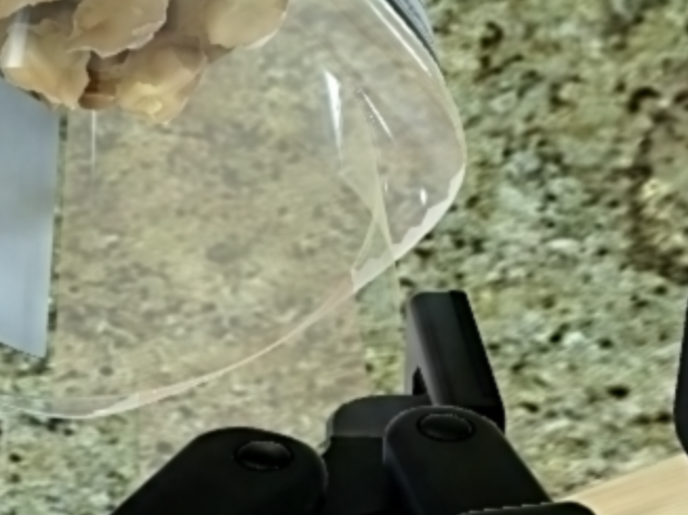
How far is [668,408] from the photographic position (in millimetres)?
530

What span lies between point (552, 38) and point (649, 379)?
0.620ft

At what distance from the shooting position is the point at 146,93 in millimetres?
295

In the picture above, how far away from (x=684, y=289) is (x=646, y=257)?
0.03m

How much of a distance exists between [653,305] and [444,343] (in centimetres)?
34.6

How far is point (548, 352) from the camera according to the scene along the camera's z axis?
1.611 ft

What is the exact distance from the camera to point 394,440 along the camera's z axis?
0.400 ft

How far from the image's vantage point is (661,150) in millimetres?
416

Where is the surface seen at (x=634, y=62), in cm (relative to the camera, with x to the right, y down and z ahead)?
(8.9, -6.0, 38.7)

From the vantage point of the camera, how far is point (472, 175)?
0.41m

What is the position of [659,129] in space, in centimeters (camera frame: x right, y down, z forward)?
(10.3, -4.2, 40.9)

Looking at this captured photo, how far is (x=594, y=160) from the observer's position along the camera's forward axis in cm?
41.6

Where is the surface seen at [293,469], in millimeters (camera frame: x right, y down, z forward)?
(-5, 20, 115)

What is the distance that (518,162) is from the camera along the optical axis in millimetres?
413

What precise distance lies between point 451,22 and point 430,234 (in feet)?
0.30

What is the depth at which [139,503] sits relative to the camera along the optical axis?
10.8cm
